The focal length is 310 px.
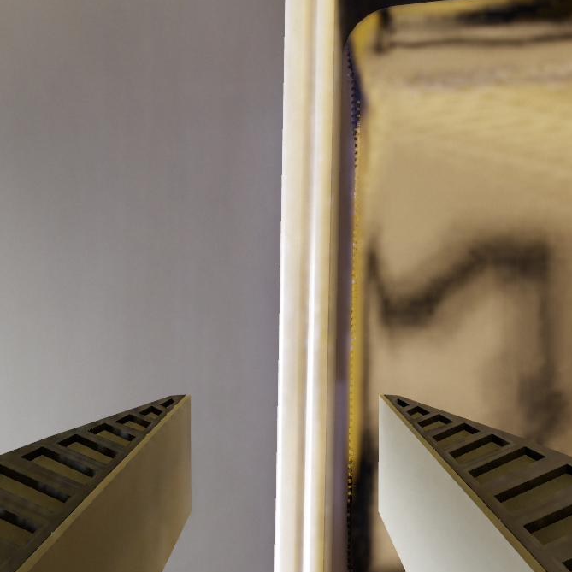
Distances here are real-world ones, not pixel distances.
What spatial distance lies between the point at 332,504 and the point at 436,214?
137mm

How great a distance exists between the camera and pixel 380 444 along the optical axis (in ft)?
0.220

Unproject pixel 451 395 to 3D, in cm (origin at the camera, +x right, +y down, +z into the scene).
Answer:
(7.6, 5.0, 13.6)

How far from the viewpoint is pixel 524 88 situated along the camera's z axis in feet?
0.448

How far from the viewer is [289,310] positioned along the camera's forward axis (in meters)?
0.098

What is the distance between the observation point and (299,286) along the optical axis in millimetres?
97

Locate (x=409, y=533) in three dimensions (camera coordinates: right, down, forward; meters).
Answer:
(0.022, 0.043, 0.051)

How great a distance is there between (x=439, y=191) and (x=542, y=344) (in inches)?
3.18

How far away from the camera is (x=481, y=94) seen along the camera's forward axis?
13.9cm

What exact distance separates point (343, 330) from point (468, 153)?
97 mm

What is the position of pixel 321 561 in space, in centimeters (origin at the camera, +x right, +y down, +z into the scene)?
(1.1, 8.9, 9.4)

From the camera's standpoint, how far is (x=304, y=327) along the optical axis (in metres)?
0.098

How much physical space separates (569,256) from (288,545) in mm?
159

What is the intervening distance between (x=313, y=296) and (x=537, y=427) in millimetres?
122

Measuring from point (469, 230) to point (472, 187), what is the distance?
1.9 cm

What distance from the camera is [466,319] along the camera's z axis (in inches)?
5.38

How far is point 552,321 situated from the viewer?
5.18 inches

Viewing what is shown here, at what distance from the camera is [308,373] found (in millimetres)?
98
